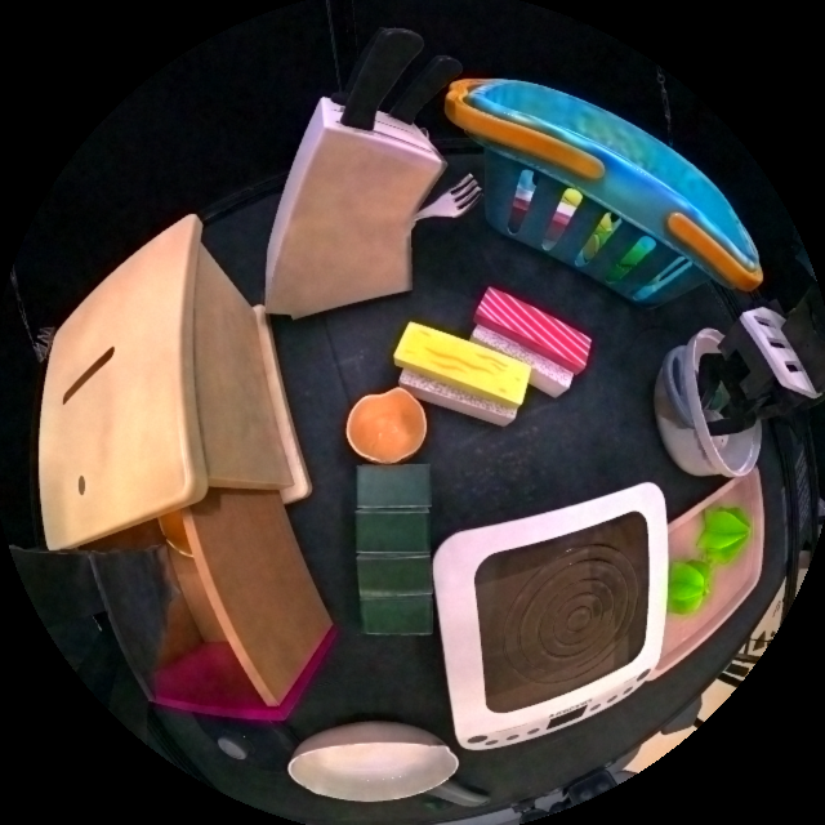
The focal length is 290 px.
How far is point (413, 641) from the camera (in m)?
0.146
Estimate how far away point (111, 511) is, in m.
0.062
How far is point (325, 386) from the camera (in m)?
0.189
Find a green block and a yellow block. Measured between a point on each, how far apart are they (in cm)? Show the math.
Green block: pixel (384, 491), depth ≈ 13.6 cm
Yellow block: pixel (453, 362), depth ≈ 15.6 cm
Offset across the image ≈ 7.4 cm
Depth offset = 15.6 - 13.6 = 2.0 cm
Total distance = √(offset across the image² + depth offset²) = √(7.4² + 2.0²) = 7.7 cm
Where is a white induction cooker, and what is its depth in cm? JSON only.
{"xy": [521, 640], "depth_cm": 11.6}
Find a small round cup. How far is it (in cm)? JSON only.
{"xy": [391, 417], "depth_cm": 18.0}
